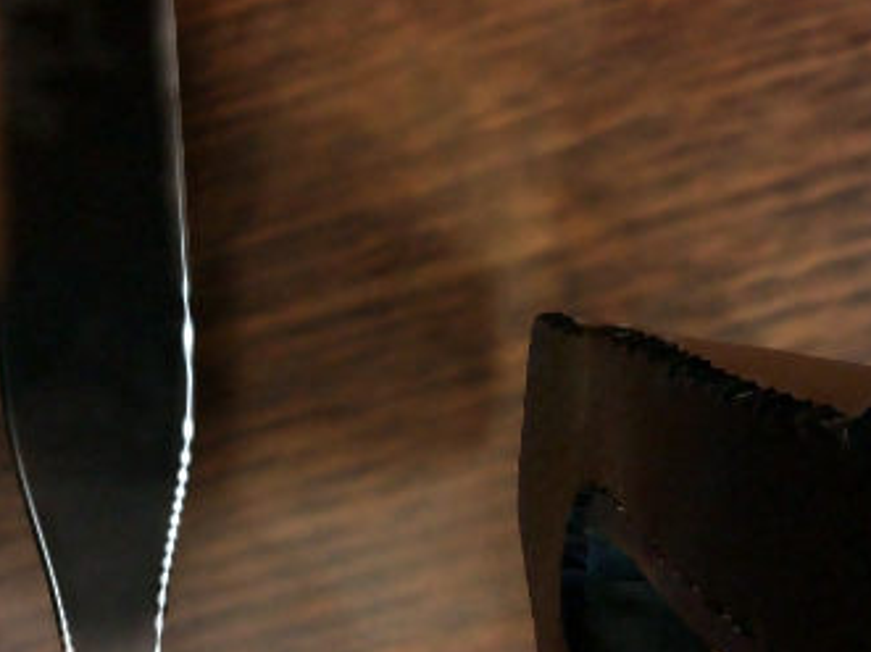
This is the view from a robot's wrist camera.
**What's the left-right separation from the fingertips to point 382,219? Tell me briefly.**
For point 382,219: 9 mm right.

**wrist cam says up or down from the gripper's centerline for point 859,6? Tell me briefly.**
That's a move up.

**does the gripper need to shift right to line up with point 859,6
True or false?**
true

**How far forward along the gripper's pointing direction does point 382,219 sit relative to the gripper's fingertips? Tell me briefly.**
Roughly 6 mm ahead of the tips.

**Robot, how far forward along the gripper's pointing direction is point 859,6 from your fingertips? Tell me briefly.**
Looks like 7 mm.

